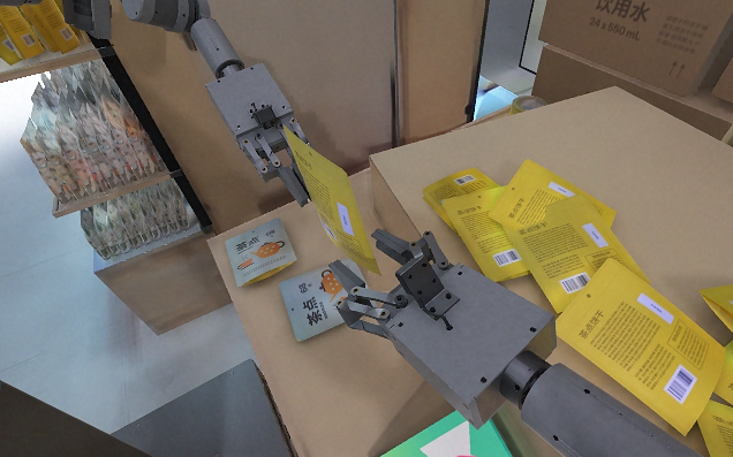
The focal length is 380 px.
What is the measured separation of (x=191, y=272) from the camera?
1.460 m

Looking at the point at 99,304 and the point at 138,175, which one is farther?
the point at 99,304

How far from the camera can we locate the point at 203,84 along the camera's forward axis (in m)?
1.078

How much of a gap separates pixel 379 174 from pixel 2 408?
0.703 meters

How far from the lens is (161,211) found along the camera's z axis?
1.313 meters

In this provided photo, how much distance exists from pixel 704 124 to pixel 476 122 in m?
0.597

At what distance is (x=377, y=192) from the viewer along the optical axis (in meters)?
0.947

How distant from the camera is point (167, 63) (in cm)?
100.6

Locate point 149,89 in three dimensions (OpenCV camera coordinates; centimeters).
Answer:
(-58.7, -37.7, 102.3)

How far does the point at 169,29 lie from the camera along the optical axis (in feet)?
1.860

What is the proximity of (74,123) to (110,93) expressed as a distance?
0.721 ft

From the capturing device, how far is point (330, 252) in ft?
3.115

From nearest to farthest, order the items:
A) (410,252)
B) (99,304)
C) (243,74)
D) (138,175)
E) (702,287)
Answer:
(410,252) < (243,74) < (702,287) < (138,175) < (99,304)

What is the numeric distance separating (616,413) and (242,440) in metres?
0.910

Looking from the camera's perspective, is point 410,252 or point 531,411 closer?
point 531,411

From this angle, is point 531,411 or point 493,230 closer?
point 531,411

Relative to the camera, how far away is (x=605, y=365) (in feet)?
1.603

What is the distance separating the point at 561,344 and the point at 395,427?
12.37 inches

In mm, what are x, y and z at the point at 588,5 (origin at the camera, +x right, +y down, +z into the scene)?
(655, -660, 1113)

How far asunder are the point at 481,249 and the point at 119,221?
1.190 meters

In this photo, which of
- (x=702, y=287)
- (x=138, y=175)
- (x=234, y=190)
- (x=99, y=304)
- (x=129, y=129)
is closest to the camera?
(x=702, y=287)

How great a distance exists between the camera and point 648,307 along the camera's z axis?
20.45 inches

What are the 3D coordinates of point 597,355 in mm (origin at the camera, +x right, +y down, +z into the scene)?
(303, 166, 495)
